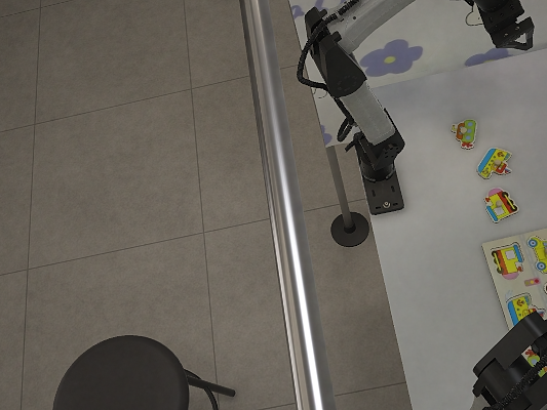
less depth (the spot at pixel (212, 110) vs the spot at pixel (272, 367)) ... spot at pixel (272, 367)
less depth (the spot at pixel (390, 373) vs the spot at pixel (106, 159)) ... spot at pixel (390, 373)
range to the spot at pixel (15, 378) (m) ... 2.32
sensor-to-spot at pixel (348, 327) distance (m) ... 2.19
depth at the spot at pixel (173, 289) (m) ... 2.36
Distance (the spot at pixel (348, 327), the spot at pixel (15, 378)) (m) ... 1.02
